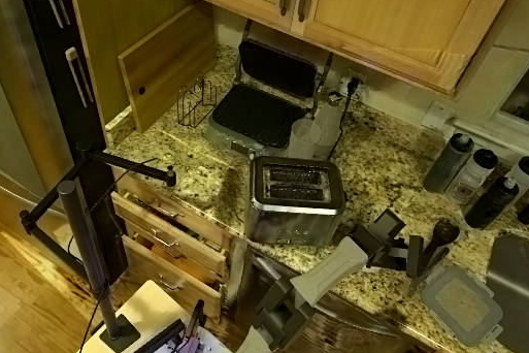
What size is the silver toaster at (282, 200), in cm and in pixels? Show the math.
True size ≈ 27.1 cm
Endpoints: (245, 198), (345, 204)
Size in the image = √((345 - 245)² + (204 - 198)²) = 100 px
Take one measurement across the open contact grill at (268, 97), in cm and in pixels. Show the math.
True size ≈ 37.7 cm
Endpoints: (245, 157), (287, 51)
Size in the image = √((287 - 245)² + (157 - 51)²) = 114 px
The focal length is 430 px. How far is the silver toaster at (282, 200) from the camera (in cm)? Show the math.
Depth = focal length × true size / size in the image = 430 × 27.1 / 100 = 116.5 cm
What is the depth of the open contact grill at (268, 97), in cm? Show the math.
Depth = focal length × true size / size in the image = 430 × 37.7 / 114 = 142.2 cm
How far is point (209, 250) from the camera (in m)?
1.433
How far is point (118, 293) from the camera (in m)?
2.003
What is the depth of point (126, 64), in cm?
129.9
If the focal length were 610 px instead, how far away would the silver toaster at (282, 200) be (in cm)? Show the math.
Depth = focal length × true size / size in the image = 610 × 27.1 / 100 = 165.3 cm
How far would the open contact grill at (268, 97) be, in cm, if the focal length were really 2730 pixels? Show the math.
Depth = focal length × true size / size in the image = 2730 × 37.7 / 114 = 902.8 cm
